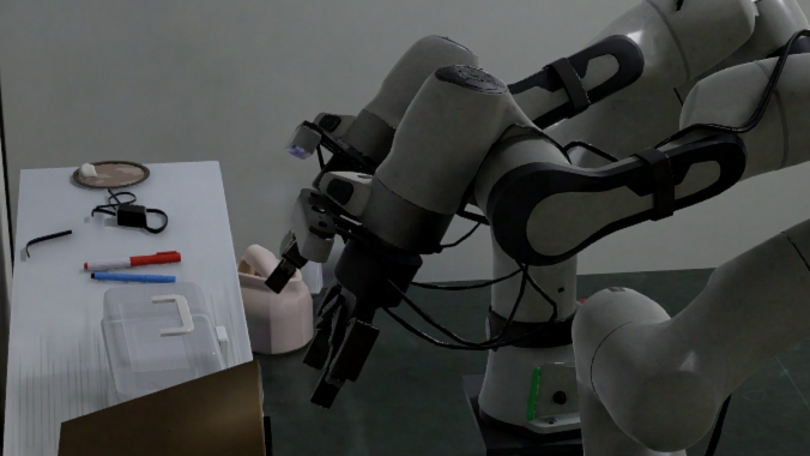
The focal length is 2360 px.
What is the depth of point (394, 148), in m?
2.272
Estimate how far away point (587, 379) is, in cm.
247.2
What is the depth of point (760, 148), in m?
2.292
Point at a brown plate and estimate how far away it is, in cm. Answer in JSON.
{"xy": [92, 173], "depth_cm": 400.1}
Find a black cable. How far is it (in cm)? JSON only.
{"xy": [135, 214], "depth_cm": 379.0}
